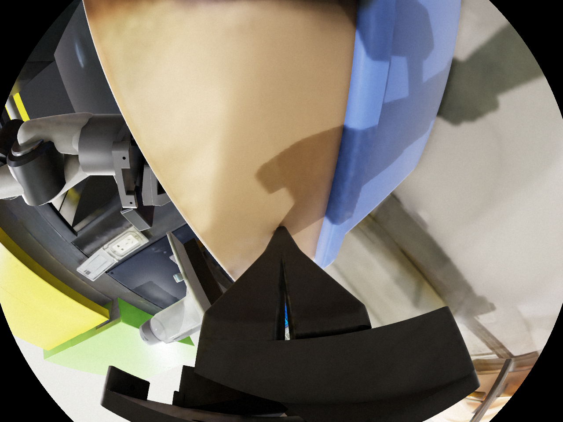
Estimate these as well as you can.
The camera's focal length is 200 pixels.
the spot at x=189, y=256 distance from the blue plastic bin at pixel x=383, y=89 - 13.6 inches.
the spot at x=507, y=256–the spot at x=313, y=24 distance - 15.7 inches.
the spot at x=257, y=238–the spot at x=407, y=38 distance - 6.0 inches.
the blue plastic bin at pixel x=383, y=89 distance to camera - 2.8 inches.
larger camera distance the spot at x=276, y=286 or the spot at x=106, y=283 - The spot at x=106, y=283.
the spot at x=507, y=256 distance to camera - 6.9 inches.
the spot at x=407, y=38 camera distance - 3.0 inches.
depth of the spot at x=257, y=238 - 4.3 inches.
